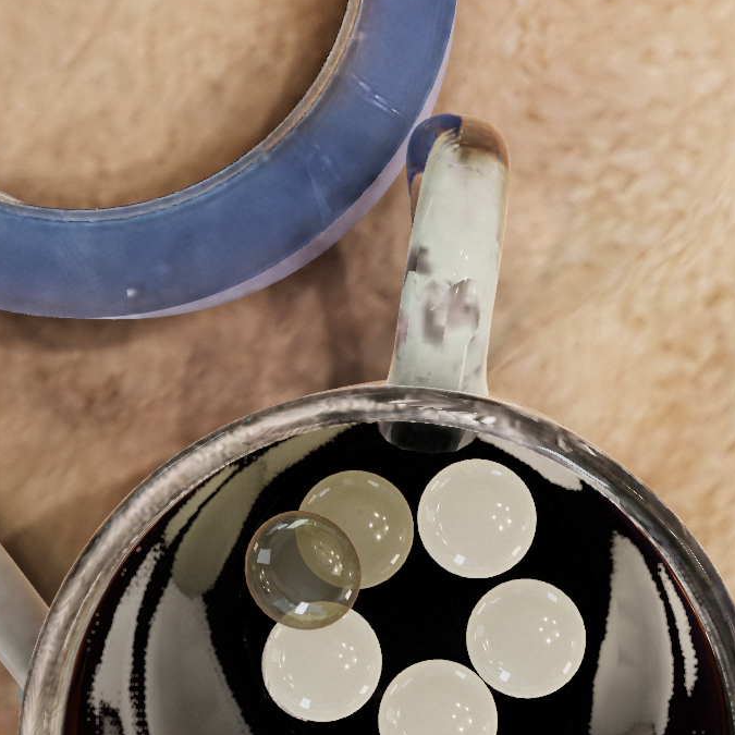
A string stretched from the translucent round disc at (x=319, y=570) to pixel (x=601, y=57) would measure 9.1 cm.
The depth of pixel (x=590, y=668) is 21.1 cm.
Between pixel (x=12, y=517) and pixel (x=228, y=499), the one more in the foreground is pixel (x=228, y=499).
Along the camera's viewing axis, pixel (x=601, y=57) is 21.5 cm out.
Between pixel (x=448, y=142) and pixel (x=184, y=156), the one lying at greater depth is pixel (x=184, y=156).
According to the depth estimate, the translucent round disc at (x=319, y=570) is 20.1 cm from the camera.
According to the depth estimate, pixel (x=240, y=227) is 19.3 cm from the camera.
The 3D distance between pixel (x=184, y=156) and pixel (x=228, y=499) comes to 6.2 cm.
